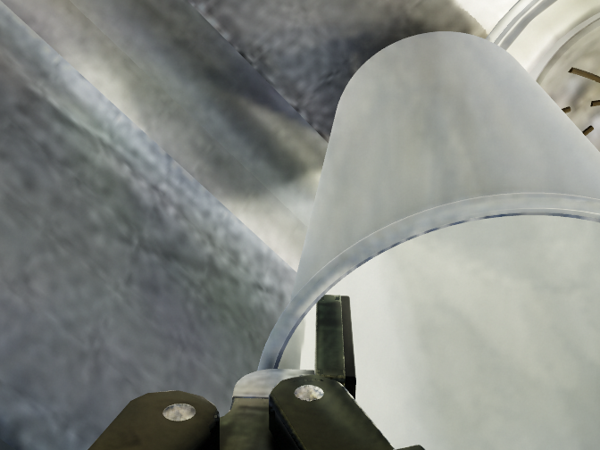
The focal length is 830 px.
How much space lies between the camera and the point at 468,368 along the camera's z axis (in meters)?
0.205

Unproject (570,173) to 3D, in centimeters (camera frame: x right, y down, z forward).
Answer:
(4.5, -0.9, 13.8)

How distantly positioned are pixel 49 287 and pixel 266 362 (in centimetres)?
6.4

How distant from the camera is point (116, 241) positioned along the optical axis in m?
0.206

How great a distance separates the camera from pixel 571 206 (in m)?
0.120

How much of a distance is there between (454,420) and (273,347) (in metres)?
0.074

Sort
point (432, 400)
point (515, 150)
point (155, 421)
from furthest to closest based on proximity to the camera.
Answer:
point (432, 400) > point (515, 150) > point (155, 421)

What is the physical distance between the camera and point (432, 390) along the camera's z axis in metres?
0.199

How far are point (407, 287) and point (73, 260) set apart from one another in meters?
0.089

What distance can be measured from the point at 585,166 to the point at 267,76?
12.6 centimetres

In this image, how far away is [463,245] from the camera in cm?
23.8

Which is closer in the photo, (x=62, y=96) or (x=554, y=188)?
(x=554, y=188)

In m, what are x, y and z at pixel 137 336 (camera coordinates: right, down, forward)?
(-0.037, 0.026, 0.192)

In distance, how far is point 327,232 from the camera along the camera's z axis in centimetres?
15.0

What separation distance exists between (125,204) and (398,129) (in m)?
0.085

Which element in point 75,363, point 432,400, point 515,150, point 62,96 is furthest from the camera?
point 62,96

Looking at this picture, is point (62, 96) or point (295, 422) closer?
point (295, 422)

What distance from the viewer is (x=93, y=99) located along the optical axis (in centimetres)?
23.1

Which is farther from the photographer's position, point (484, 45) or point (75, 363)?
point (484, 45)

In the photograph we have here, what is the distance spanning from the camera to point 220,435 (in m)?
0.118

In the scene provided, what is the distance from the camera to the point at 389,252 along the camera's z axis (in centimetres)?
23.3

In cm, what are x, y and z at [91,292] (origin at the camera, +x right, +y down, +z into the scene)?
(-4.7, 1.5, 18.8)
